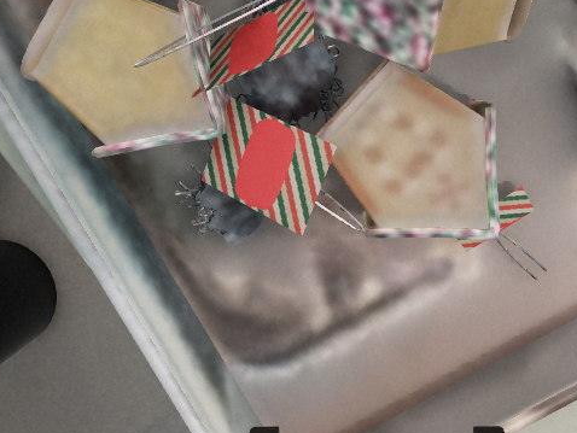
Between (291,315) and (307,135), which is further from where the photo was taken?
(291,315)

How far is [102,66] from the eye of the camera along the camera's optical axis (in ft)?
0.904

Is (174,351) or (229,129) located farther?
(174,351)

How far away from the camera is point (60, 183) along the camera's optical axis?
11.52 inches

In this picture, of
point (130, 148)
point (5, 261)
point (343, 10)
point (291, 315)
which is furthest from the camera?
point (5, 261)

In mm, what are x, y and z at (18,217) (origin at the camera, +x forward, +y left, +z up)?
(823, 309, -1)

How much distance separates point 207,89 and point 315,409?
16.2 centimetres

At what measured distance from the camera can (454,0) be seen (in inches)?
9.60

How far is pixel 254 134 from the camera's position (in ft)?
0.898

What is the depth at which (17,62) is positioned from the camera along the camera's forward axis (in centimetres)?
30.5

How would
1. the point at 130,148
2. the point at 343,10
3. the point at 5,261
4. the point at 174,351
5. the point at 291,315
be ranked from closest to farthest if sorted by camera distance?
the point at 343,10
the point at 130,148
the point at 174,351
the point at 291,315
the point at 5,261

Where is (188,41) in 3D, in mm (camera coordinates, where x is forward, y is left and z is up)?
(267, 37, 66)

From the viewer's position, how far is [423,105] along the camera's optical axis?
26.7 cm

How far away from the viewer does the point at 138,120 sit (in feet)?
0.915

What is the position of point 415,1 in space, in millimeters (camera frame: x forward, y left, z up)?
(238, -44, 74)

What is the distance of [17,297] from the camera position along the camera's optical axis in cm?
74.6

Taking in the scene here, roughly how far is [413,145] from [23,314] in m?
0.596

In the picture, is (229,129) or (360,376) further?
(360,376)

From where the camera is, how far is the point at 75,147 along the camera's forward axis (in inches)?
12.29

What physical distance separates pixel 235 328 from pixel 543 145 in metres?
0.165

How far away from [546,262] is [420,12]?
0.455 feet

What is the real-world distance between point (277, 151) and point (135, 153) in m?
0.086

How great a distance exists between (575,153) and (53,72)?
0.223m
